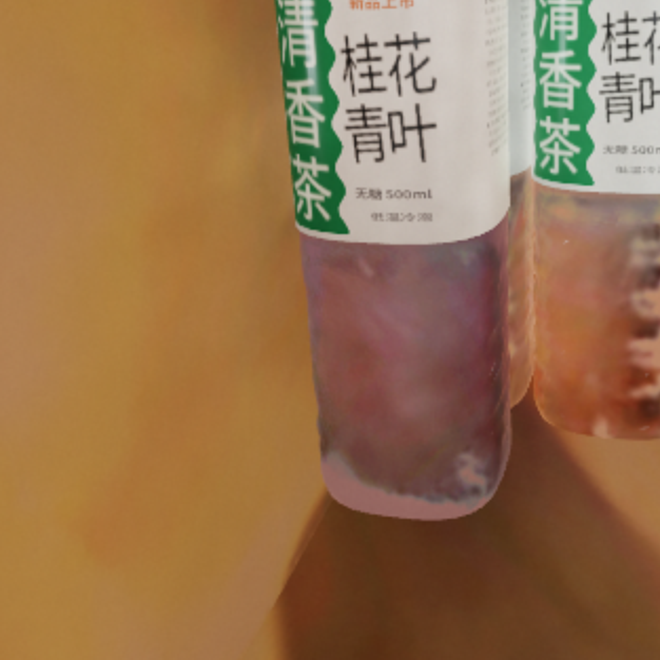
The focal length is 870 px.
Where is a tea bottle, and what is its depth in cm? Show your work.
Pixel: (435, 262)
Edges: (293, 193), (509, 182)
Size in the image = sqrt((509 - 293)^2 + (193 - 182)^2) = 216 px
Actual size: about 6.0 cm
Depth = focal length * actual size / size in the image = 870 * 6.0 / 216 = 24.2 cm
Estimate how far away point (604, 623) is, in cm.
23.9
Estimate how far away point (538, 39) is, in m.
0.267
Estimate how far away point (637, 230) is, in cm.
27.2
